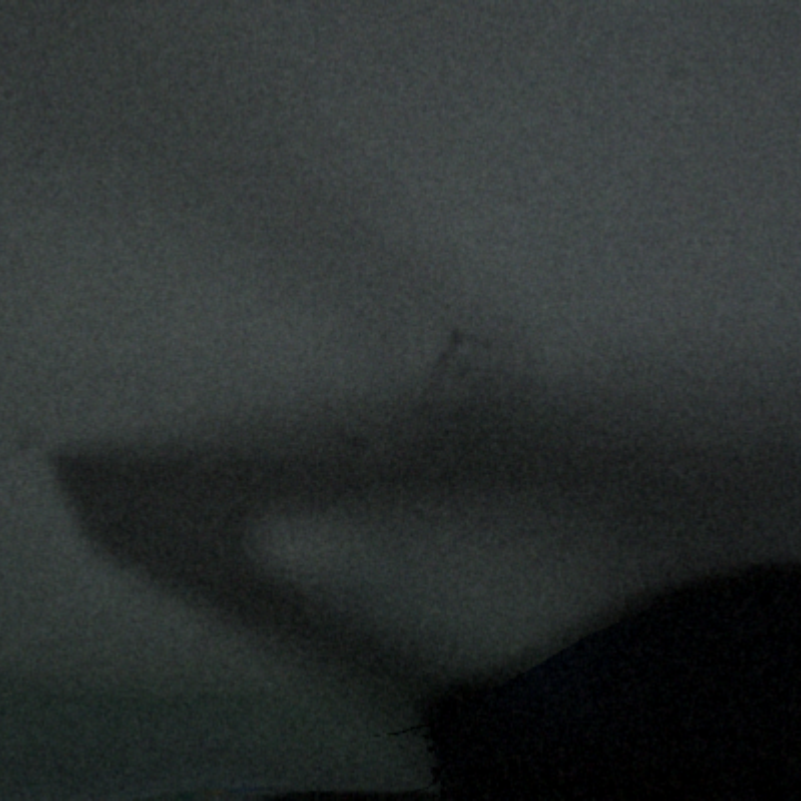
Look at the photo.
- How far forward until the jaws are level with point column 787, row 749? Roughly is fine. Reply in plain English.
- In the pointing direction, the distance still to close between the jaws and point column 787, row 749 is 0.03 metres.
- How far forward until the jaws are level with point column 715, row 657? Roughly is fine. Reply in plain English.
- In the pointing direction, the distance still to close between the jaws and point column 715, row 657 is 0.03 metres.
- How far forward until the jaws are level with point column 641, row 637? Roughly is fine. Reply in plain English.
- In the pointing direction, the distance still to close between the jaws and point column 641, row 637 is 0.03 metres.
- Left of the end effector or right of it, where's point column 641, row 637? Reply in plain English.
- Measured against the claw, point column 641, row 637 lies right.
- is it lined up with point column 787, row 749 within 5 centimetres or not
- No.
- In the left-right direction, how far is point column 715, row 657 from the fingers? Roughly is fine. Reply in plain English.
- Taken left-right from the claw, point column 715, row 657 is located 0.05 metres right.
